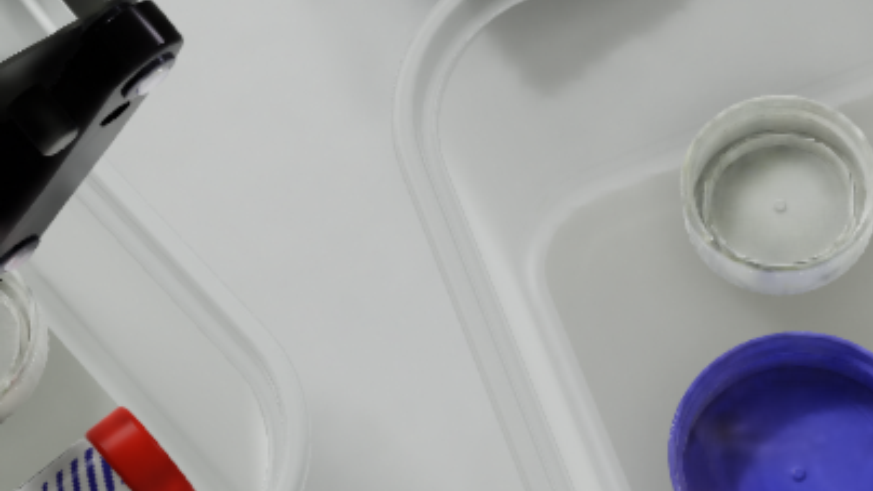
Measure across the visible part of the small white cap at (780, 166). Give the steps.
True size ≈ 3.4 cm
Endpoints: (780, 95), (780, 296)
Apparent size = 296 − 95 = 201 px
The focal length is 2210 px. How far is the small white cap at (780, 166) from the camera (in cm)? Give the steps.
Depth = focal length × true size / apparent size = 2210 × 3.4 / 201 = 37.4 cm
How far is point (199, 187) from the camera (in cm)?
37.4
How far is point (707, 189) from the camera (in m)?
0.363
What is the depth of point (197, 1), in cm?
38.9
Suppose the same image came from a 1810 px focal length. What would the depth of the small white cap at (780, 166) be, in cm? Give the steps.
Depth = focal length × true size / apparent size = 1810 × 3.4 / 201 = 30.6 cm
